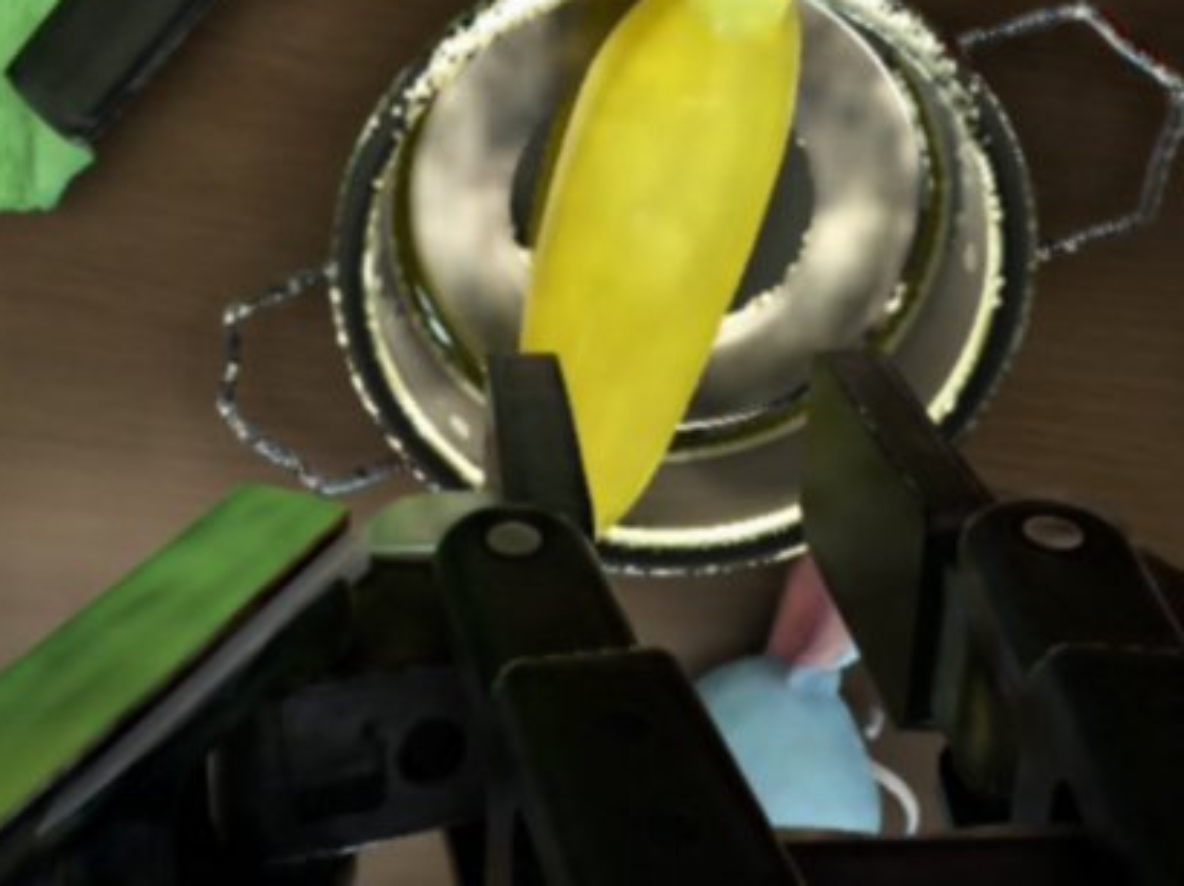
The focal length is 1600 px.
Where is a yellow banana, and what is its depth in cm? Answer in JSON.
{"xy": [726, 62], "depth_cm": 20.8}
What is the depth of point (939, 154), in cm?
24.6
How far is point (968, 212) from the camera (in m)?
0.24
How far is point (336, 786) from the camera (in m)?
0.12
